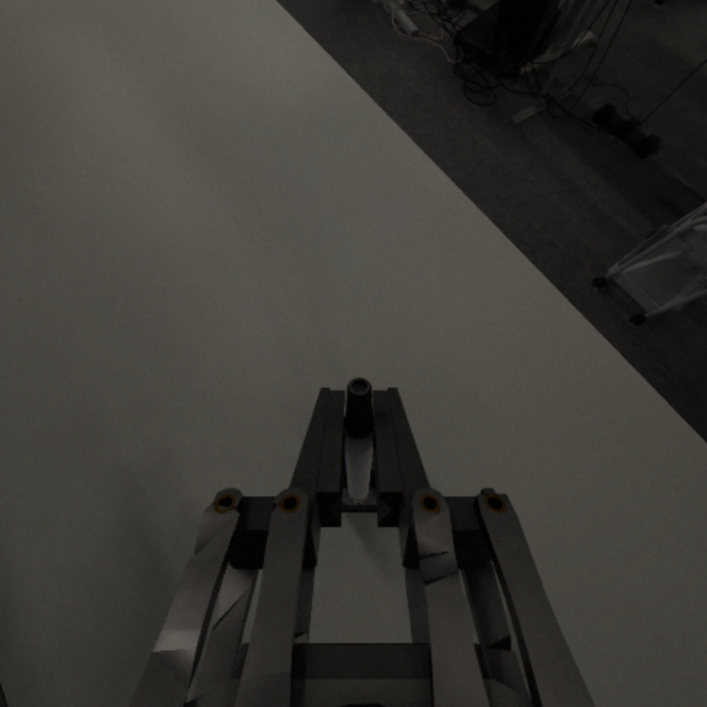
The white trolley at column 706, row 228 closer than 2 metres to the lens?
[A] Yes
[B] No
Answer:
[A]
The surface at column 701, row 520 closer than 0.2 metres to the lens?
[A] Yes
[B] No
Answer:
[B]
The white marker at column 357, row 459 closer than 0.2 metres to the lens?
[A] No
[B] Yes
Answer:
[B]
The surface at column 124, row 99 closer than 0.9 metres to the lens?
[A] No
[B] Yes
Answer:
[B]
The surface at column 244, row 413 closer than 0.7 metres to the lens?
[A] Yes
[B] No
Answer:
[A]
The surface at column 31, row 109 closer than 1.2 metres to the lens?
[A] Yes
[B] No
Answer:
[A]
